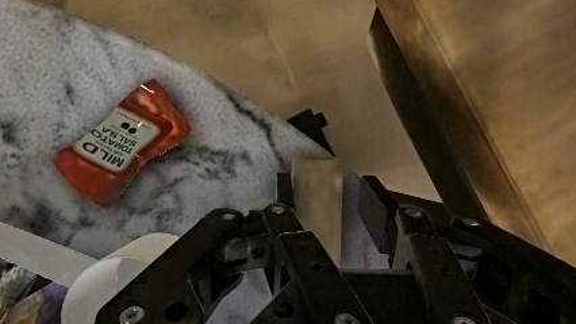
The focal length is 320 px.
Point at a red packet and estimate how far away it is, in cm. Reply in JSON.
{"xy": [123, 151], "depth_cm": 16.8}
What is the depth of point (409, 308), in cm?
8.0
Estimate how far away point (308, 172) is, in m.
0.166
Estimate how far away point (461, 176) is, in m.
0.202
